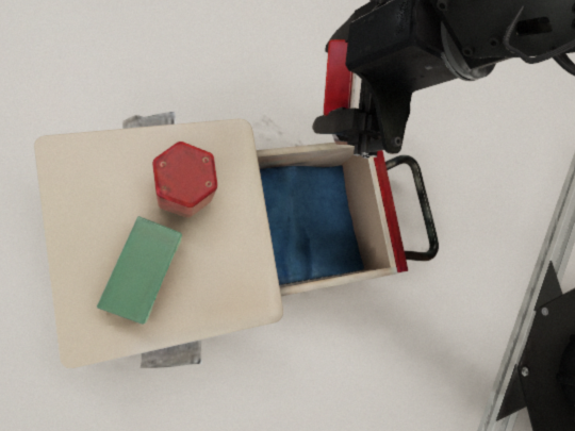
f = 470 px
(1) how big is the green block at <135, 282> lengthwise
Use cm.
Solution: Roughly 6 cm.
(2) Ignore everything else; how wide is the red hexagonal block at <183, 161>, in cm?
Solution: I'd say 4 cm.
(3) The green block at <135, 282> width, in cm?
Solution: Around 3 cm, I'd say.
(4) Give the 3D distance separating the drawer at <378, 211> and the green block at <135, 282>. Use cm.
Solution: Looks like 20 cm.
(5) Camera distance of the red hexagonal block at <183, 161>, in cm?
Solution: Depth: 29 cm.
